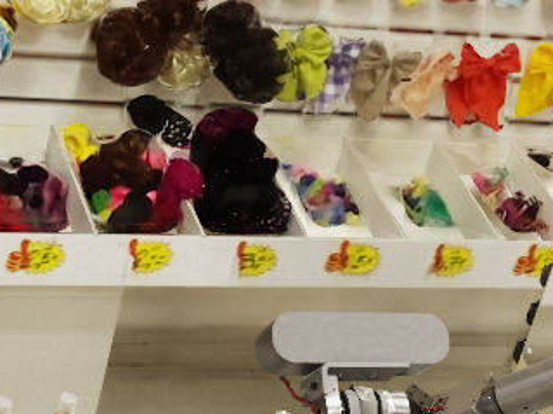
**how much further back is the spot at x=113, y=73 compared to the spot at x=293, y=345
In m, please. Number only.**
2.47

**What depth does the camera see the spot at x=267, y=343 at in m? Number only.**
1.76

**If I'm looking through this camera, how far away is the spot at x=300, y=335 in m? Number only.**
1.76

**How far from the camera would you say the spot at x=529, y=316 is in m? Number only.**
3.02

